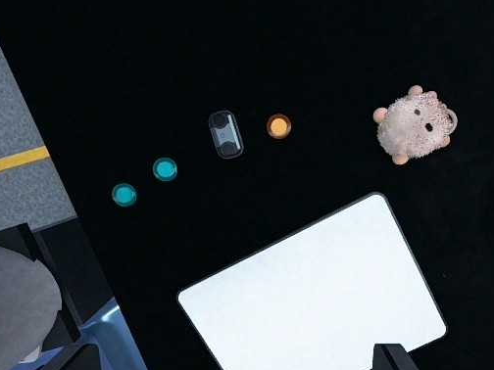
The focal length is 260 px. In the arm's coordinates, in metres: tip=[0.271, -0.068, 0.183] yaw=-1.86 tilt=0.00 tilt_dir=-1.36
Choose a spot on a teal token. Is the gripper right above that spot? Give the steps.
Teal token: at (169, 167)
Going straight down, the gripper lands at: (262, 203)
Gap right in the image ~ -0.111 m
Gap up in the image ~ 0.046 m
Image right, in the arm's axes = (cos(yaw), sin(yaw)) = (cos(-1.86), sin(-1.86)) = (-0.285, -0.958)
Image up, in the arm's axes = (-sin(yaw), cos(yaw)) = (0.958, -0.285)
Move = gap right * image right + gap up * image up = -0.111 * (-0.285, -0.958) + 0.046 * (0.958, -0.285) = (0.076, 0.093) m
Target = tip + move = (0.271, -0.068) + (0.076, 0.093) = (0.347, 0.025) m
Length of the move = sqrt(0.076**2 + 0.093**2) = 0.120 m
Lined up (within 0.02 m)? 0.120 >= 0.02, so no
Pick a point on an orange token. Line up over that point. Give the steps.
Orange token: at (277, 121)
Going straight down, the gripper lands at: (262, 203)
Gap right in the image ~ 0.019 m
Gap up in the image ~ 0.100 m
Image right, in the arm's axes = (cos(yaw), sin(yaw)) = (cos(-1.86), sin(-1.86)) = (-0.285, -0.958)
Image up, in the arm's axes = (-sin(yaw), cos(yaw)) = (0.958, -0.285)
Move = gap right * image right + gap up * image up = 0.019 * (-0.285, -0.958) + 0.100 * (0.958, -0.285) = (0.090, -0.047) m
Target = tip + move = (0.271, -0.068) + (0.090, -0.047) = (0.361, -0.115) m
Length of the move = sqrt(0.090**2 + (-0.047)**2) = 0.102 m
Lined up to begin with (within 0.02 m)? 0.102 >= 0.02, so no
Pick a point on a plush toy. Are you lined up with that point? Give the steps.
Plush toy: at (401, 124)
Going straight down, the gripper lands at: (262, 203)
Gap right in the image ~ 0.149 m
Gap up in the image ~ 0.092 m
Image right, in the arm's axes = (cos(yaw), sin(yaw)) = (cos(-1.86), sin(-1.86)) = (-0.285, -0.958)
Image up, in the arm's axes = (-sin(yaw), cos(yaw)) = (0.958, -0.285)
Move = gap right * image right + gap up * image up = 0.149 * (-0.285, -0.958) + 0.092 * (0.958, -0.285) = (0.046, -0.169) m
Target = tip + move = (0.271, -0.068) + (0.046, -0.169) = (0.317, -0.237) m
Length of the move = sqrt(0.046**2 + (-0.169)**2) = 0.175 m
Lined up (within 0.02 m)? 0.175 >= 0.02, so no
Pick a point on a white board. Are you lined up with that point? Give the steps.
White board: at (276, 298)
Going straight down, the gripper lands at: (262, 203)
Gap right in the image ~ 0.019 m
Gap up in the image ~ -0.126 m
Image right, in the arm's axes = (cos(yaw), sin(yaw)) = (cos(-1.86), sin(-1.86)) = (-0.285, -0.958)
Image up, in the arm's axes = (-sin(yaw), cos(yaw)) = (0.958, -0.285)
Move = gap right * image right + gap up * image up = 0.019 * (-0.285, -0.958) + (-0.126) * (0.958, -0.285) = (-0.126, 0.018) m
Target = tip + move = (0.271, -0.068) + (-0.126, 0.018) = (0.145, -0.050) m
Length of the move = sqrt((-0.126)**2 + 0.018**2) = 0.127 m
Lined up (within 0.02 m)? 0.127 >= 0.02, so no
